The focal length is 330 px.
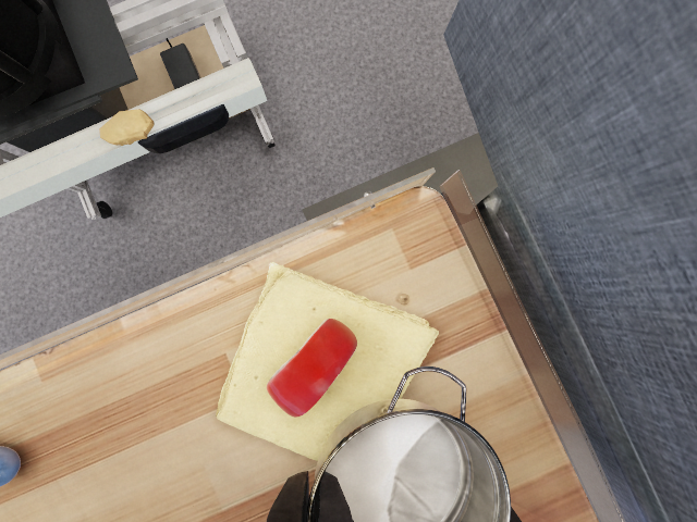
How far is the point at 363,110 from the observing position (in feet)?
2.790

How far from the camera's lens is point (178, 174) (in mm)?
815

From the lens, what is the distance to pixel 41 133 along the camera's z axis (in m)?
0.562

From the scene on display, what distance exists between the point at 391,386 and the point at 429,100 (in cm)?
83.3

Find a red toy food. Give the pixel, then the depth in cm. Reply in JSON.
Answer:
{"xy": [307, 364], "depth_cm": 17.8}

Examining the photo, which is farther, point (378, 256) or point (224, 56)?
point (224, 56)

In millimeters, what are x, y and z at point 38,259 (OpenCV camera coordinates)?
(-772, -4, 783)

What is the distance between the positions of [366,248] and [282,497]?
0.143m

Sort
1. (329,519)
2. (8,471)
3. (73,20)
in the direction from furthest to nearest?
(73,20), (8,471), (329,519)

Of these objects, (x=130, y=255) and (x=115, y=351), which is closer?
(x=115, y=351)

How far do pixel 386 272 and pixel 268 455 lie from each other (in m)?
0.141

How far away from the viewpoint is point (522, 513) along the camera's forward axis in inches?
8.56

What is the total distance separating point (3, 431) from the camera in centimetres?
20.3

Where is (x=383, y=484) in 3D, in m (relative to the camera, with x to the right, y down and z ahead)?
(0.019, 0.123, 0.183)

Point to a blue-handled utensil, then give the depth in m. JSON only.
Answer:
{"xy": [1, 465], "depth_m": 0.190}

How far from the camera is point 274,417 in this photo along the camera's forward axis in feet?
0.670

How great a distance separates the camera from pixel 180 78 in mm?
705

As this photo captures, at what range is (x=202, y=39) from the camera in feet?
2.462

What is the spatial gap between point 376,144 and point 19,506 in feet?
2.747
